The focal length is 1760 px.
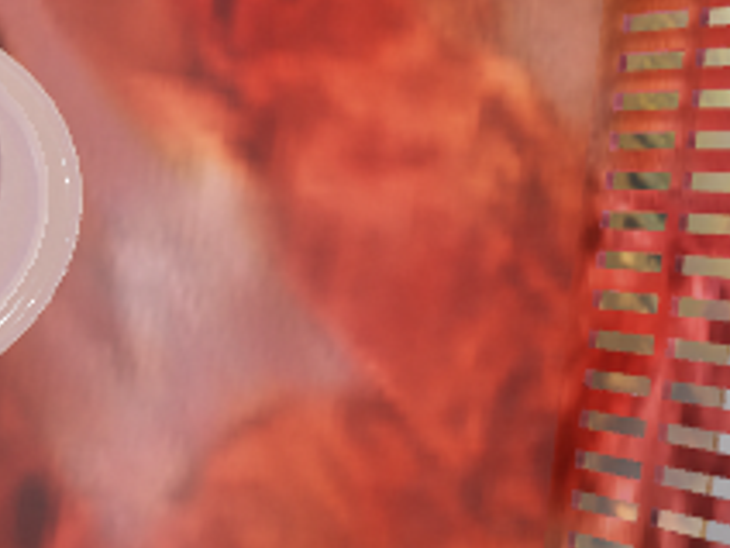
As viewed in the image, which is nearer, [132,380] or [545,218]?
[132,380]

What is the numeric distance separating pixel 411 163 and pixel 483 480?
2.53 inches

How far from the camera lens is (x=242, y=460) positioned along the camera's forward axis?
1.099 ft

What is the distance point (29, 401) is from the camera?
0.321 metres

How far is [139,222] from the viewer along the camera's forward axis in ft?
1.068

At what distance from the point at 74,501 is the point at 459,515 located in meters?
0.075

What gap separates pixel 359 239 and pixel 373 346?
21 mm

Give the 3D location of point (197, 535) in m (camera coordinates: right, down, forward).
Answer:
(-0.030, 0.048, 0.333)

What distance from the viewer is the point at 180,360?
0.330 meters

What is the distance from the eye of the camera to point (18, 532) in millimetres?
322

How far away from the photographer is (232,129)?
13.00 inches

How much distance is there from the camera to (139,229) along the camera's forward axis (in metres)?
0.326

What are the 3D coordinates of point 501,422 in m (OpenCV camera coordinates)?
(0.027, 0.029, 0.352)

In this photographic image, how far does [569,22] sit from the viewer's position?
0.352 m

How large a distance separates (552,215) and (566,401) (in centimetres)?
3.8

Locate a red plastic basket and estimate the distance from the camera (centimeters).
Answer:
(270, 115), 33.3 centimeters
